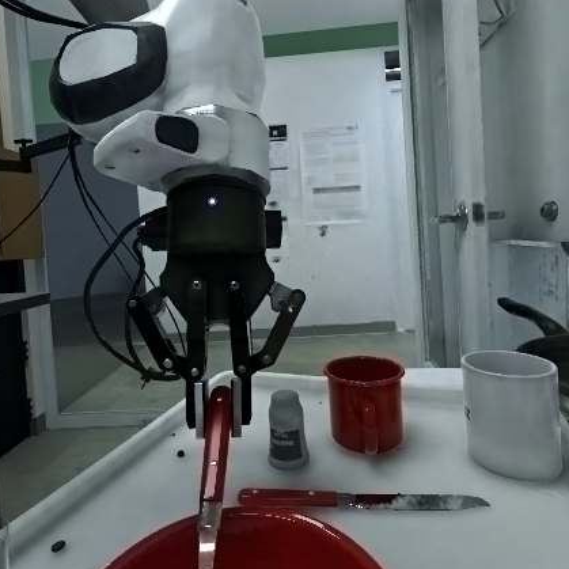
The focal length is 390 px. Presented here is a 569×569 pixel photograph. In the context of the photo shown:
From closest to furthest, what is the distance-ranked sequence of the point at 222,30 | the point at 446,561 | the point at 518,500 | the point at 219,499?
the point at 219,499, the point at 222,30, the point at 446,561, the point at 518,500

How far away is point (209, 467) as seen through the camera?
0.803 feet

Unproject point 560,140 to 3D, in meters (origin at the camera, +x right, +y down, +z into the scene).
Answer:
(0.765, -0.416, 1.103)

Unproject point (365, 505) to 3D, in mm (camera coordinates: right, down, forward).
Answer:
(67, 181, 358)

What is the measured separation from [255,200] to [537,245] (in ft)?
4.088

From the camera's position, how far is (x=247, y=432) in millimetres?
501

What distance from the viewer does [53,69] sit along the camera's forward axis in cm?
28.4

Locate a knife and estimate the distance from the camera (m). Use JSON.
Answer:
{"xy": [270, 499], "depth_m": 0.363}

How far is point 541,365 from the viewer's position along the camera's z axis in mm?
418

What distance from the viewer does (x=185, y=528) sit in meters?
0.258

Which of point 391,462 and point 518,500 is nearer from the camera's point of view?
point 518,500

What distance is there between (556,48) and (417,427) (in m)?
1.170

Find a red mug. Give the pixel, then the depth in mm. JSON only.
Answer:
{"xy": [364, 406], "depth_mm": 412}

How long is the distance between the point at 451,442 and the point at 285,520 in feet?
0.879

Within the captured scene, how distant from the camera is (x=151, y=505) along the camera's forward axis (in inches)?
14.73

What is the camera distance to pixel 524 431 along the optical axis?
1.241ft

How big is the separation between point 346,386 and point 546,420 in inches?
6.99

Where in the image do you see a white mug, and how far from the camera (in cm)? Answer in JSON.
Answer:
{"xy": [509, 401], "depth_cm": 37.8}

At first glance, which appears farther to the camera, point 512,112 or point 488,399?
point 512,112

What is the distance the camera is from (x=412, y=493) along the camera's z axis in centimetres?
37.7
